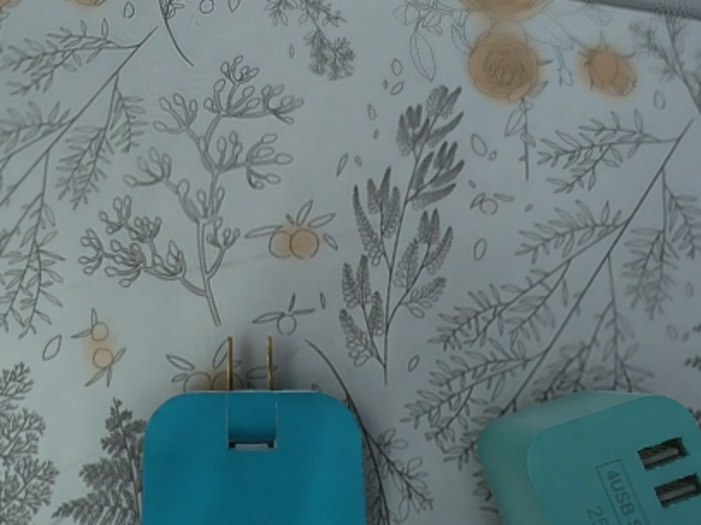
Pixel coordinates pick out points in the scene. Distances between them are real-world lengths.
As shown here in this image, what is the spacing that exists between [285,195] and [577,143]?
0.11 metres

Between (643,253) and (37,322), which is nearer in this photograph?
(37,322)

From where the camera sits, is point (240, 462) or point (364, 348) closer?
point (240, 462)

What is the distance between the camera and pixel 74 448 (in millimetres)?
161

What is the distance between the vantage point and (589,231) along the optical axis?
214 millimetres

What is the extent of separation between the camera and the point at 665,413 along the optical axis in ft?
0.56

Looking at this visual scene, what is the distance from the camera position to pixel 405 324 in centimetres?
19.3

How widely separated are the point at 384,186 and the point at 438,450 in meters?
0.09

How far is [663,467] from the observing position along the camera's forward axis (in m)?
0.17

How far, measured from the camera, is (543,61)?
0.23 m

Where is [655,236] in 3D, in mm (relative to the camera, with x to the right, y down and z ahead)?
(103, -9, 218)

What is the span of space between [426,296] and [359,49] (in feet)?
0.32

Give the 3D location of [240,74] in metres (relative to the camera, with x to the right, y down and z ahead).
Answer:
(-0.043, -0.071, 0.200)

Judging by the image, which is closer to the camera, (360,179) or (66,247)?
(66,247)

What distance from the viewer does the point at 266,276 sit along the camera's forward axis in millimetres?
186

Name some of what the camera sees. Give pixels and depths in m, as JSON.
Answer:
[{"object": "bright blue plug adapter", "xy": [195, 506], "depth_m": 0.151}]

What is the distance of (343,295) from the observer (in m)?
0.19

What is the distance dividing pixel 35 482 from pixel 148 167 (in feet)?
0.37
